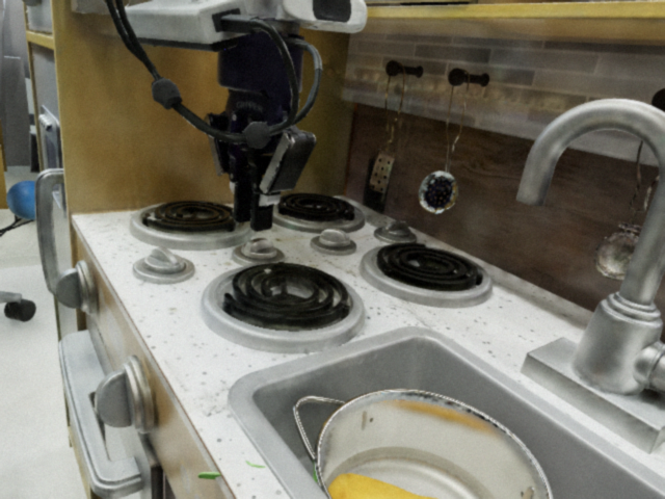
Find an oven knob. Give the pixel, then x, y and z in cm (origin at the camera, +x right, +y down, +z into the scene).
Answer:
(113, 413), at (-15.8, 11.8, 34.8)

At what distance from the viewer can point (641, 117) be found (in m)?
0.283

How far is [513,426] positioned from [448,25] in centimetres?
32.7

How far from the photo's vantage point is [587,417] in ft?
1.029

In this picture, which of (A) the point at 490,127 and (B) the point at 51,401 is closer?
(A) the point at 490,127

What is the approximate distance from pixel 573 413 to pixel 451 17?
0.970 feet

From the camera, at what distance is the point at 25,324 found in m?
1.315

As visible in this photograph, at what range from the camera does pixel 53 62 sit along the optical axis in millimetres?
545

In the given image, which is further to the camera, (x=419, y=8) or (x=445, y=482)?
(x=419, y=8)

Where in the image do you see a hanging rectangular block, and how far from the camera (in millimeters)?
[383,184], 593 millimeters

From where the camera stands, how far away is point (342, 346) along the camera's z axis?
1.158 ft

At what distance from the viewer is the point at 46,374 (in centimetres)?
113.7

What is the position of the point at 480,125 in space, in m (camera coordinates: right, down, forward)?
(0.157, -0.132, 0.513)

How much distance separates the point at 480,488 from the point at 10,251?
6.195 feet

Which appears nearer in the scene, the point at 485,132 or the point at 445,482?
the point at 445,482

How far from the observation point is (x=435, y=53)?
550 millimetres

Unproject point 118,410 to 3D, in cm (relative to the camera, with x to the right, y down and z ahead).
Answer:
(-15.5, 11.7, 35.0)

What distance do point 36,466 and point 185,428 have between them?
0.816 metres

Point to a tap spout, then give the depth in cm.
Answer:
(637, 124), 28.5 cm

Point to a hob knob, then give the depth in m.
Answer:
(260, 248), 0.486 m

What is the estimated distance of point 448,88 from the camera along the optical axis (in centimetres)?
54.2
